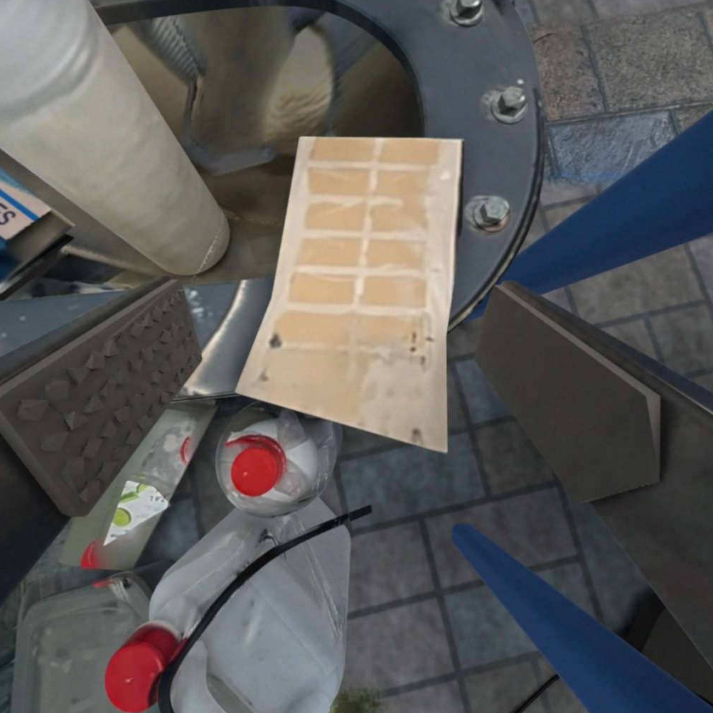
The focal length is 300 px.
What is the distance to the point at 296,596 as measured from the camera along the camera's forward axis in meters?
0.265

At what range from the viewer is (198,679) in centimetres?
21.4

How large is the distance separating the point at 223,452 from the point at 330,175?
27.1 cm

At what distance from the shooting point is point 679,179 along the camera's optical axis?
0.165 metres

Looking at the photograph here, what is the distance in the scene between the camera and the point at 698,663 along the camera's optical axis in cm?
43.0

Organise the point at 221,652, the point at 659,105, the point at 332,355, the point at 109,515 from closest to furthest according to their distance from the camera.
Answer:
the point at 332,355, the point at 221,652, the point at 109,515, the point at 659,105

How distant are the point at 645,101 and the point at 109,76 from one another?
911 mm

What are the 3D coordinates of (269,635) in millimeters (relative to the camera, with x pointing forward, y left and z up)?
(236, 68, -218)

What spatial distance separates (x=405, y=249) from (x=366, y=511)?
0.247 meters

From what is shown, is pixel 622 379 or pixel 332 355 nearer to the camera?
pixel 622 379

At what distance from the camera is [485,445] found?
51.1 centimetres

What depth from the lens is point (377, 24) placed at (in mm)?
150

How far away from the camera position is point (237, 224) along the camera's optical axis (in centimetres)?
22.6

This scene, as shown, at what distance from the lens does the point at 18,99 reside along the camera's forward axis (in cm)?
9.3

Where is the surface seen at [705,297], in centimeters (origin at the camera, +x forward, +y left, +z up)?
(54.2, -62.9, 10.7)

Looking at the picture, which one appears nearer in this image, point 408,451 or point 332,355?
point 332,355

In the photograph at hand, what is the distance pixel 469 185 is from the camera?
0.137m

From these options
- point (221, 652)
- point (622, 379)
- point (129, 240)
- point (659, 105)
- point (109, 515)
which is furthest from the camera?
point (659, 105)

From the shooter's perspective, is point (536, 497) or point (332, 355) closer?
point (332, 355)

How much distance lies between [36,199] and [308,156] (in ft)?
0.459

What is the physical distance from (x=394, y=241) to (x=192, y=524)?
0.573m

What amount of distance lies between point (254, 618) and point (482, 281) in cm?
29.4

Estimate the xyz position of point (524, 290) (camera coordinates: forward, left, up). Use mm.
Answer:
(75, -42, 17)
